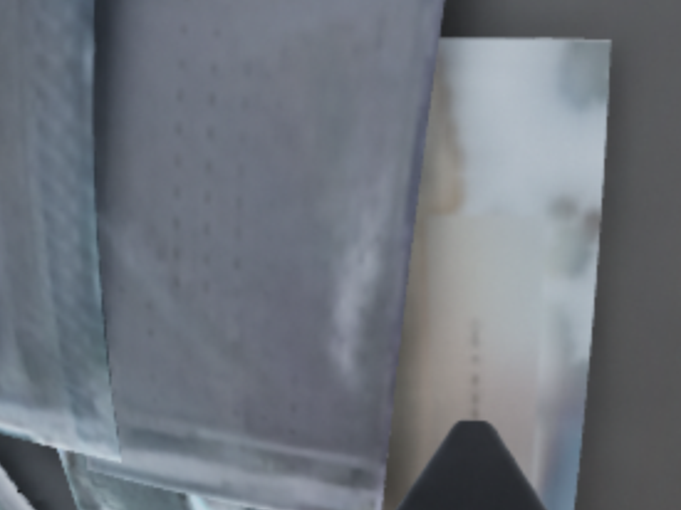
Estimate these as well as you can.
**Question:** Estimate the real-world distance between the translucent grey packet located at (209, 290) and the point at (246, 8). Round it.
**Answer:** 0.04 m

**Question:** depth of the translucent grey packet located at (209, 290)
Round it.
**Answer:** 0.10 m

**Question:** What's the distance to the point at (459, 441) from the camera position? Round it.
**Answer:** 0.08 m

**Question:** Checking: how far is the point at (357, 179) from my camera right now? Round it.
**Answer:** 0.09 m

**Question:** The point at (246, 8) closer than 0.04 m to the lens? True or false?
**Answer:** false

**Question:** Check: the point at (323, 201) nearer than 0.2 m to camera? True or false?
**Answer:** true

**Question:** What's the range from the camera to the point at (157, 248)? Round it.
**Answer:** 0.10 m

